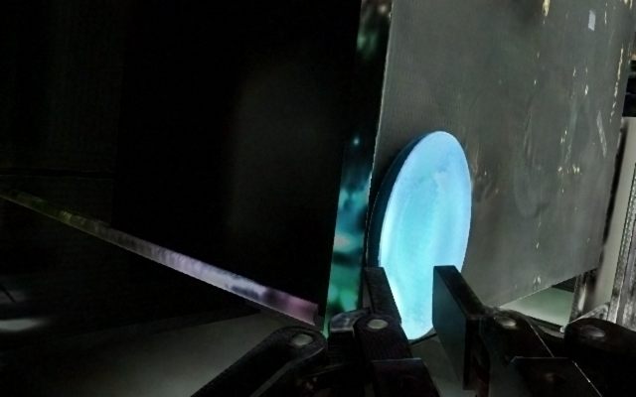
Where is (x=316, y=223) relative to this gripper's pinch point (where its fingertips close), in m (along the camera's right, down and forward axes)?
(-0.030, -0.019, 0.086)

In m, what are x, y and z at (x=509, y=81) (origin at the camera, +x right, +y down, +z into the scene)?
(0.126, -0.077, 0.332)

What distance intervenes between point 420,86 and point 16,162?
2.490 feet

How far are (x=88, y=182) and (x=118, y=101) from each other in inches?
6.03

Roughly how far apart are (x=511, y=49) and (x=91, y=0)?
76.4cm

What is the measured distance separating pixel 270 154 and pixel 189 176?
76 mm

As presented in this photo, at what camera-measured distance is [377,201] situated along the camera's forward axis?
8.65 inches

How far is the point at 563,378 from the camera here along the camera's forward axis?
0.092 m

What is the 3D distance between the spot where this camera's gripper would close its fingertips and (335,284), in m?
0.077

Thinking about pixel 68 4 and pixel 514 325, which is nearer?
pixel 514 325

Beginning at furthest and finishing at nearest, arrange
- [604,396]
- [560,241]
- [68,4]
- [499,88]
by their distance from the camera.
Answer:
1. [68,4]
2. [560,241]
3. [499,88]
4. [604,396]

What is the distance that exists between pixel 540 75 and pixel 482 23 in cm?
10.8

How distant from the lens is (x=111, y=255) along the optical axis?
939mm

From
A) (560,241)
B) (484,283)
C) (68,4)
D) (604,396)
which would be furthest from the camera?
(68,4)

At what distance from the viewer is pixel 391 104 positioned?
23.3cm

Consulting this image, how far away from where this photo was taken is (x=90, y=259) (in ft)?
2.985

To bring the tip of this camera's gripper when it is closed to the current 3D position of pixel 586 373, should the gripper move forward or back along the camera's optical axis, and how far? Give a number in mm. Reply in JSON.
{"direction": "back", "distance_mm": 55}

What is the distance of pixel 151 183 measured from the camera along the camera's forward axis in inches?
13.93

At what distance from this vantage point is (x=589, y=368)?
0.369 ft

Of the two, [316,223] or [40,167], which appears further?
[40,167]

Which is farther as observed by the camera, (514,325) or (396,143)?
(396,143)

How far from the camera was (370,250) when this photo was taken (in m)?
0.221

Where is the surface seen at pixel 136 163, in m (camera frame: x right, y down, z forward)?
(-0.132, -0.026, 0.367)

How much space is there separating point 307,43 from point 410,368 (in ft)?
0.655

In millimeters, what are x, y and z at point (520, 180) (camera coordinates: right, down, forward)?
(149, -14, 372)

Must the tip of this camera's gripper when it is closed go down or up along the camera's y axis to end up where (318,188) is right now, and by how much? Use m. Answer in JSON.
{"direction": "up", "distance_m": 0.037}

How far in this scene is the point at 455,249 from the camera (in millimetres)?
273
